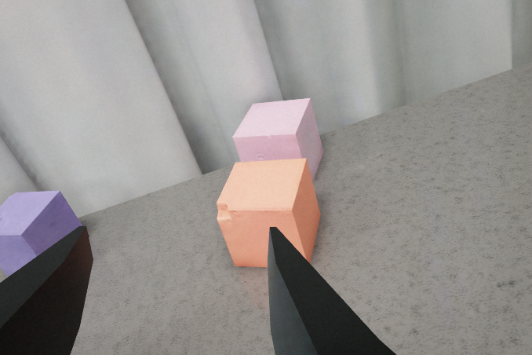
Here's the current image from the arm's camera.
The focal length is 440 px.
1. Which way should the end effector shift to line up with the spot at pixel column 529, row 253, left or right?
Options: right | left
right
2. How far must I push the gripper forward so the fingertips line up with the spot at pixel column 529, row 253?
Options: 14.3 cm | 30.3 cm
14.3 cm
